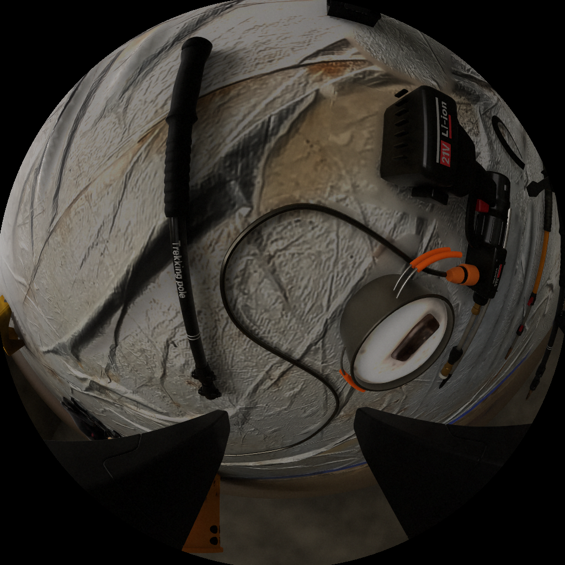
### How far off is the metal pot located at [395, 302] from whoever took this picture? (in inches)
6 inches

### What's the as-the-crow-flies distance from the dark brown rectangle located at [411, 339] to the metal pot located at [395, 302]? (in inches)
2 inches

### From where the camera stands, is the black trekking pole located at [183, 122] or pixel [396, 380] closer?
the black trekking pole located at [183, 122]

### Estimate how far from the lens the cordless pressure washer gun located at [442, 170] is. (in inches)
4 inches

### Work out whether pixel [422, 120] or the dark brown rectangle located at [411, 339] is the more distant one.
the dark brown rectangle located at [411, 339]

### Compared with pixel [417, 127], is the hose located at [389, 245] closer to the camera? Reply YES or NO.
NO

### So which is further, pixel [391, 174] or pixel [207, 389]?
pixel [207, 389]

